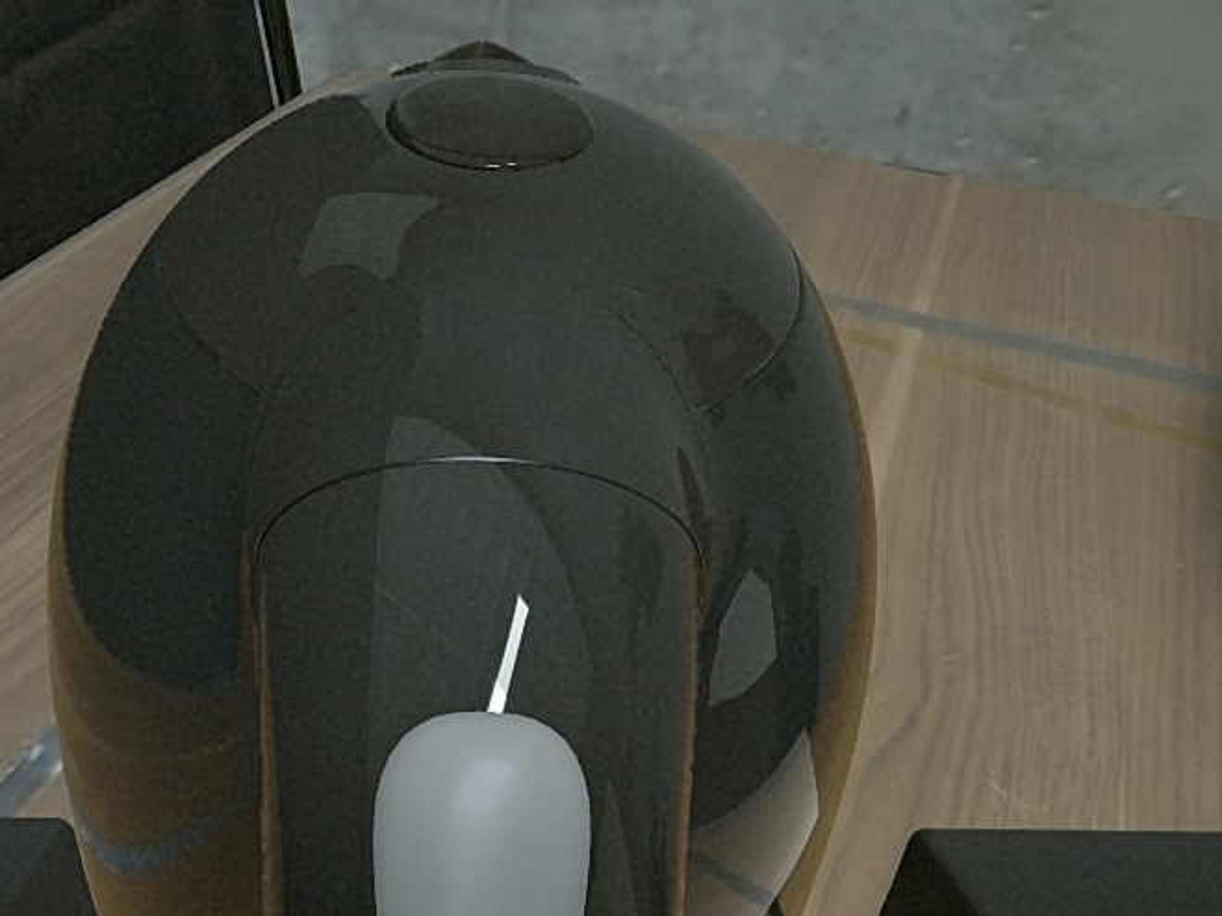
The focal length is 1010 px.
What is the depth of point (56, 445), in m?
0.501
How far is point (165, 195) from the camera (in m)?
0.705
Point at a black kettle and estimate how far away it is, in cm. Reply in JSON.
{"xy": [418, 334], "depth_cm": 10.2}
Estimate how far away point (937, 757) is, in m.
0.374
